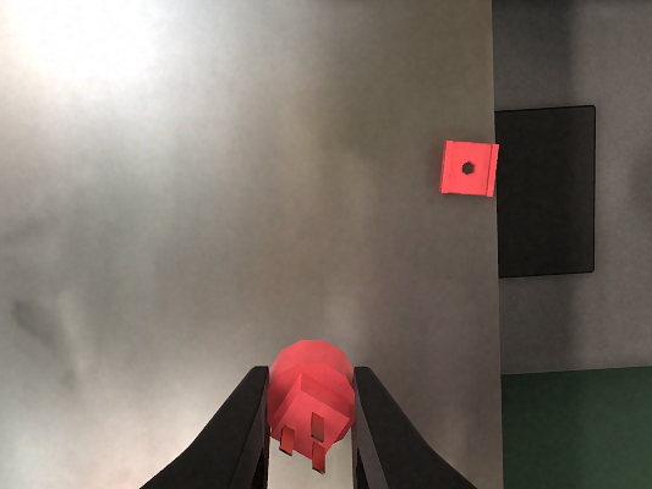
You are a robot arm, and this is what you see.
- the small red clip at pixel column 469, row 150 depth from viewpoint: 0.157 m
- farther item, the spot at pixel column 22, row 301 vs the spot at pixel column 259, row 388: the spot at pixel column 22, row 301
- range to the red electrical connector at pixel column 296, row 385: 0.105 m
